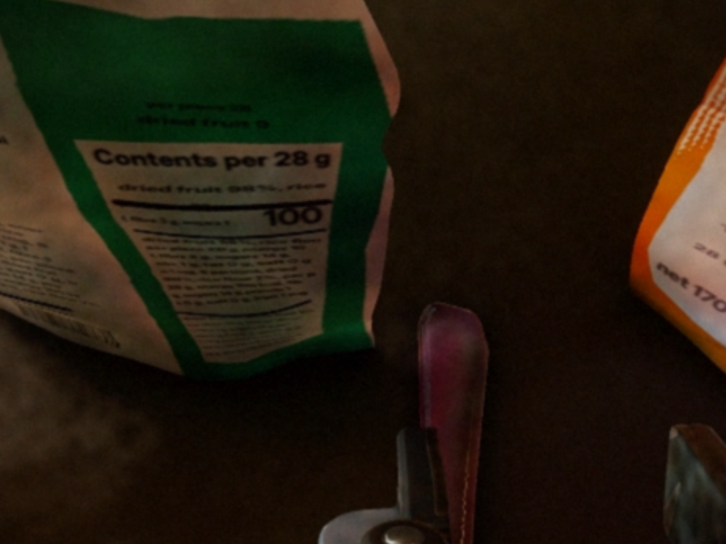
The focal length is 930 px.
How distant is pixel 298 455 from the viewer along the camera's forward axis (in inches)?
11.88

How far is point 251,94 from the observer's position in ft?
0.54

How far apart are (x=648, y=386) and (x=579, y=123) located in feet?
0.35

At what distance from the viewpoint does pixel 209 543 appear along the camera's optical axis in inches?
11.44

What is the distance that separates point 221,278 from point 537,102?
17.9 cm

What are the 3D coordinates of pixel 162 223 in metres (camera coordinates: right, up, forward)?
(-0.043, 0.010, 0.200)

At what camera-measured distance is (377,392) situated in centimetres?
31.1

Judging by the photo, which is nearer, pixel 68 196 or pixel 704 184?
pixel 68 196

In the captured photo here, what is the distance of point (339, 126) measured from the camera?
0.17 metres

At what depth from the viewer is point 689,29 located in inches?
14.73

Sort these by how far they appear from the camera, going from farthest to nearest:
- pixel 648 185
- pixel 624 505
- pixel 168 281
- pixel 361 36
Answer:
1. pixel 648 185
2. pixel 624 505
3. pixel 168 281
4. pixel 361 36

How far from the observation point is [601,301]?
0.32m

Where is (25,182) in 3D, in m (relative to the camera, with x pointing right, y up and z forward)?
(-0.067, 0.018, 0.188)

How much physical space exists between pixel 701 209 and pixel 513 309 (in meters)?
0.09

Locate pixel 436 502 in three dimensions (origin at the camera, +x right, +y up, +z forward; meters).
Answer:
(0.011, -0.034, 0.136)

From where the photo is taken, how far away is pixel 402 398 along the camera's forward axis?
1.016 ft

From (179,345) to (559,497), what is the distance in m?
0.13

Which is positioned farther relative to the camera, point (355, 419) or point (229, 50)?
point (355, 419)

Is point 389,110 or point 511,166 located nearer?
point 389,110

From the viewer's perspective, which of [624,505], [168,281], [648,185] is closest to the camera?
[168,281]

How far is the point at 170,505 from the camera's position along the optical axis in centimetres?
29.5

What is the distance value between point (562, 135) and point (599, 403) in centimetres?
10.7
